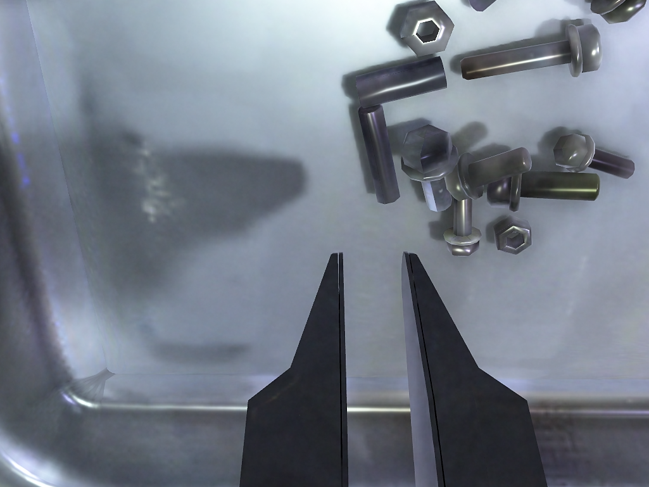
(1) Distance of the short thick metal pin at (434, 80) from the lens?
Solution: 12.9cm, roughly.
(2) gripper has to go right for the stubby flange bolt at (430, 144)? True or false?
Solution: true
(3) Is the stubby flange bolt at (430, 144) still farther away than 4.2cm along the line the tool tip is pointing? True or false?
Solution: false
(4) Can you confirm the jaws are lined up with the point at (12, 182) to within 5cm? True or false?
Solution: false
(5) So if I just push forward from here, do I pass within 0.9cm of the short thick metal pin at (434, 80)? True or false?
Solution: false
